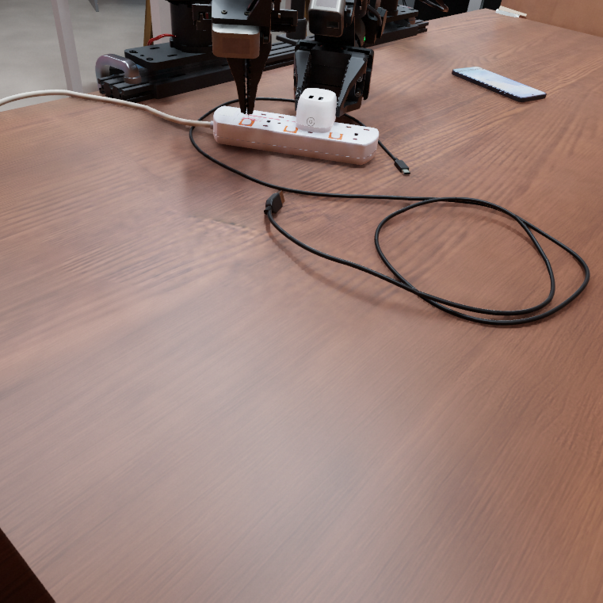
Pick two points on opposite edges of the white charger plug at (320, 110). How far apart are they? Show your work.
Actual span ≈ 4.5 cm
Edge pixels: (297, 107), (334, 113)
Apparent span = √((334 - 297)² + (113 - 107)²) = 37 px
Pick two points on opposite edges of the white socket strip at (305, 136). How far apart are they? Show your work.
Actual span ≈ 20.1 cm
Edge pixels: (210, 122), (377, 147)
Apparent span = √((377 - 210)² + (147 - 122)²) = 169 px
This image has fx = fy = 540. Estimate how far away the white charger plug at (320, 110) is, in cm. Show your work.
Distance = focal length · actual span / apparent span = 540 · 4.5 / 37 = 65.7 cm
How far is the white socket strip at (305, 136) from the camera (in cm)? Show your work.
Distance = focal length · actual span / apparent span = 540 · 20.1 / 169 = 64.2 cm
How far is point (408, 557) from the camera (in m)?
0.284
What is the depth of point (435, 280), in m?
0.480
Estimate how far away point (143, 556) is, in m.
0.271
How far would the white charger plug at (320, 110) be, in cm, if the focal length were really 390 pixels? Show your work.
Distance = focal length · actual span / apparent span = 390 · 4.5 / 37 = 47.4 cm
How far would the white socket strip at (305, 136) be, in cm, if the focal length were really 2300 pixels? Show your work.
Distance = focal length · actual span / apparent span = 2300 · 20.1 / 169 = 273.6 cm
